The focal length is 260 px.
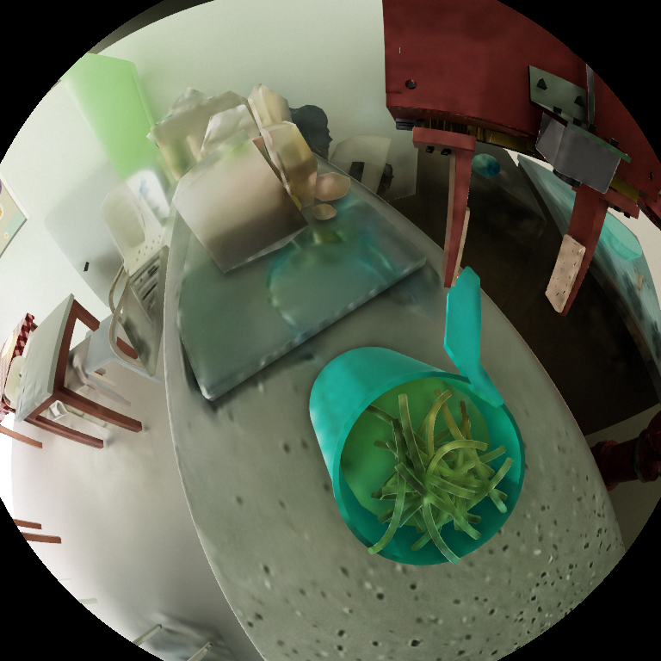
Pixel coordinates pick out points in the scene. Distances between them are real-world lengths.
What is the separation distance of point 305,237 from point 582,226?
42.2 cm

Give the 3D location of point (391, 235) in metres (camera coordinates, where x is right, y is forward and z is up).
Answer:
(0.106, 0.417, 0.167)

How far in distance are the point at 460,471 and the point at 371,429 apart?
2.87 inches

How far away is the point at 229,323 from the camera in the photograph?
35.9 centimetres

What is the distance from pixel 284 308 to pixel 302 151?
29.8cm

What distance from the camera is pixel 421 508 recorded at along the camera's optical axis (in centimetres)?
13.8

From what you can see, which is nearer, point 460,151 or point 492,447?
point 460,151

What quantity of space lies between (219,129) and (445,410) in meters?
0.764

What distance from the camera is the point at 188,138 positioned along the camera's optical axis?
1.722ft

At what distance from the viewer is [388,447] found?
6.47 inches

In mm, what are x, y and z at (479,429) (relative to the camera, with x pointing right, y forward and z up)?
(117, 166, -77)

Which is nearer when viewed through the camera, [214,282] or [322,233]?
[214,282]

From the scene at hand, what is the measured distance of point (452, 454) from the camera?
0.143 metres

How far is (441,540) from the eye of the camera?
10.9cm

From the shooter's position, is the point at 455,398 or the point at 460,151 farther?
the point at 455,398

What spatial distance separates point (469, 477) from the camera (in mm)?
130

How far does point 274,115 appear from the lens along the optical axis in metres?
0.451

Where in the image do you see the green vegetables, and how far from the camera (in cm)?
(411, 476), 13.5 cm
